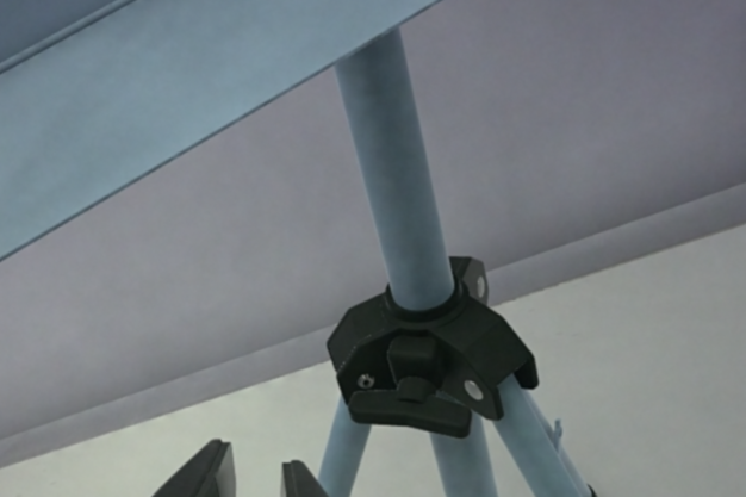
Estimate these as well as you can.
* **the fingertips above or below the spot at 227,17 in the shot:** below
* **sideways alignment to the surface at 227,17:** left by 0.7 cm
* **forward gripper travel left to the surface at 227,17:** 8.0 cm
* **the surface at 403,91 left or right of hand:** right
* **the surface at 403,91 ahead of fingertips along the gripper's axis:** 14.1 cm
